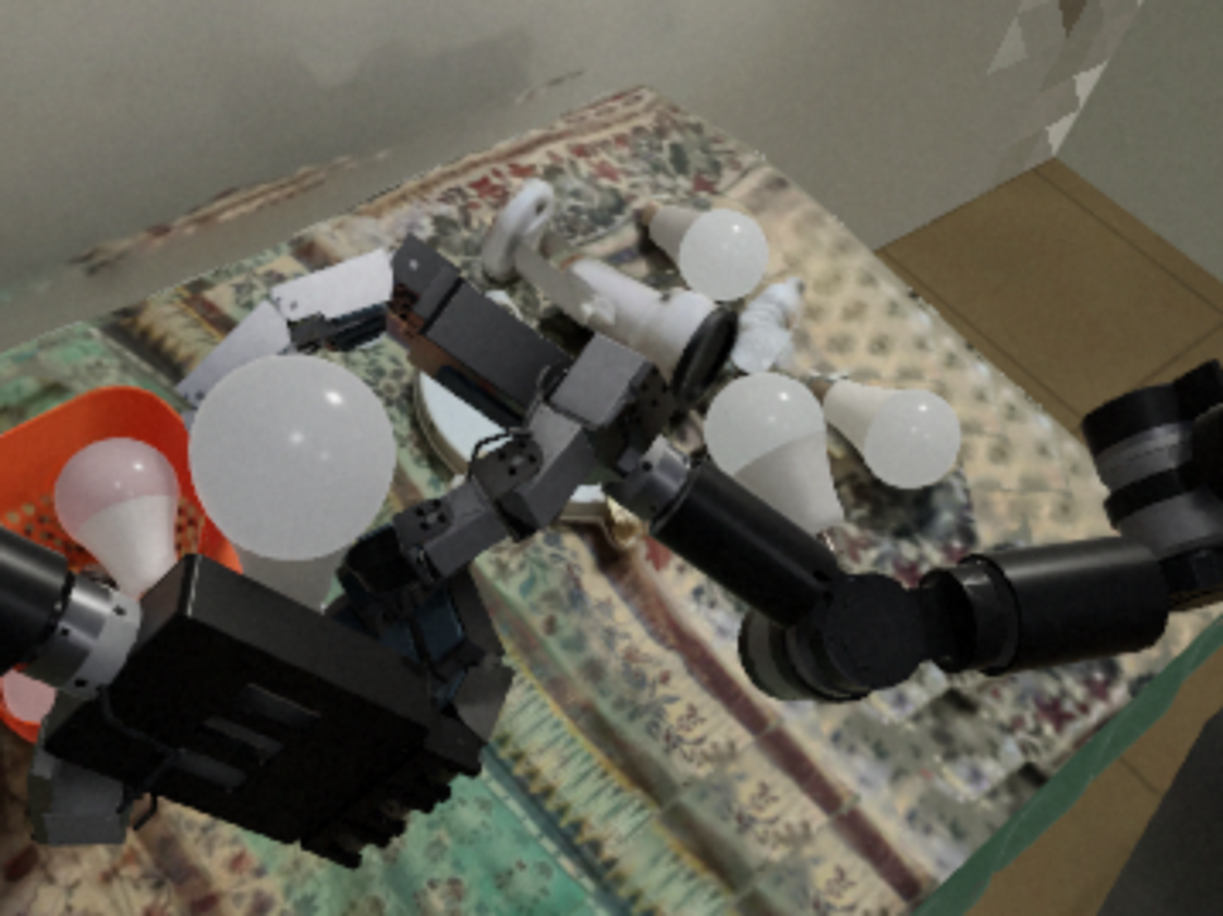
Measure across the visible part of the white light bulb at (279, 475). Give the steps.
True size ≈ 9.7 cm
Endpoints: (239, 558), (335, 365)
Size in pixels = √((335 - 239)² + (558 - 365)²) = 216 px
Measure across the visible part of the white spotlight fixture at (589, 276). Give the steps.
True size ≈ 25.0 cm
Endpoints: (498, 212), (720, 370)
Size in pixels = √((720 - 498)² + (370 - 212)²) = 272 px
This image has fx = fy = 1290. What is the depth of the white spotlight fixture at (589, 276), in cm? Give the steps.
Depth = focal length × true size / size in pixels = 1290 × 25.0 / 272 = 118.6 cm
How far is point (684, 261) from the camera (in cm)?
124.6
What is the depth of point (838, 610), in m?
0.677
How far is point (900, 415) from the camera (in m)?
1.121
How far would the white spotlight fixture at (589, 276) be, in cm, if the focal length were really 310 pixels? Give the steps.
Depth = focal length × true size / size in pixels = 310 × 25.0 / 272 = 28.5 cm
